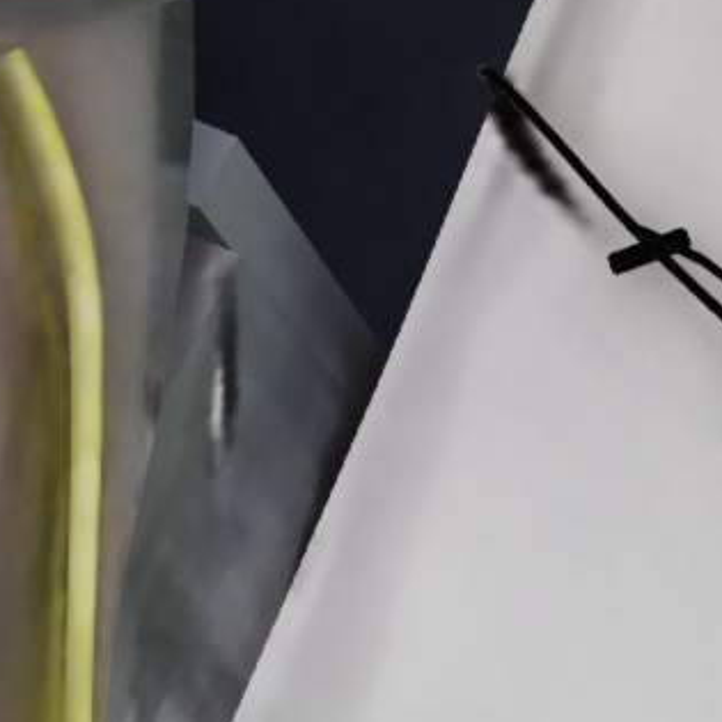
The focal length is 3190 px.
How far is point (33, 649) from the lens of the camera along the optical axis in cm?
45.6

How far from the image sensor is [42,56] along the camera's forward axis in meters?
0.474

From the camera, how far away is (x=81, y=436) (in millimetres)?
457

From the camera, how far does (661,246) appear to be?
58.5cm

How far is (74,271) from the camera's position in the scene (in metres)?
0.460

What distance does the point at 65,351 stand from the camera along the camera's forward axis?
1.540ft

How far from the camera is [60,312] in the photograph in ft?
1.546
